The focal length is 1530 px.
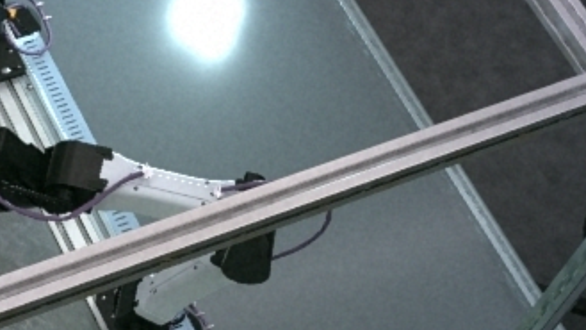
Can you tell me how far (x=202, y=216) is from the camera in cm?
122.4

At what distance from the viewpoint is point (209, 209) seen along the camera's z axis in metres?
1.229

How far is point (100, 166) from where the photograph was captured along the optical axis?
1.880 meters

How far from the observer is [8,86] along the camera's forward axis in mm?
2463

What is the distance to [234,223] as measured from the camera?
1.227 m

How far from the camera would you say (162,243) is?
1.203m

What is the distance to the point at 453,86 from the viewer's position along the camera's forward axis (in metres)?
3.664

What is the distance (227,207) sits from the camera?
1234 mm
